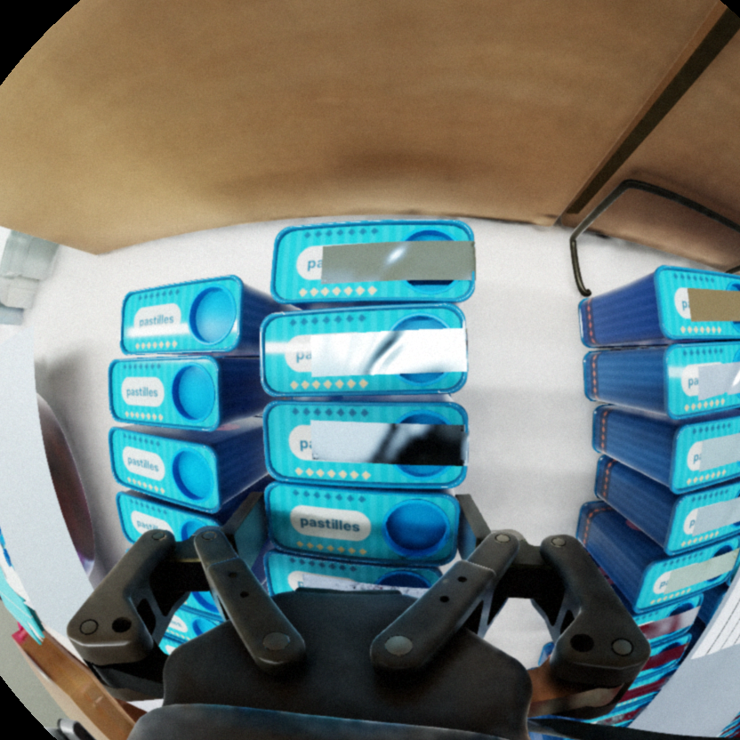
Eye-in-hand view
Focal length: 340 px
**Question:** Of pixel (736, 200) and pixel (84, 584), which lies nearer to the camera?
**Answer:** pixel (736, 200)

**Question:** How far from the camera would you say pixel (485, 598) is?
**Answer:** 2.9 inches

**Question:** Find the distance between pixel (96, 166) and the camera.
**Answer:** 4.9 inches

**Question:** Pixel (440, 440) is how far from the camera?
**Answer:** 4.9 inches

**Question:** Calculate the distance from pixel (673, 512) to pixel (440, 440).
**Answer:** 4.8 inches

**Question:** Depth to pixel (309, 555), please.
**Answer:** 5.3 inches

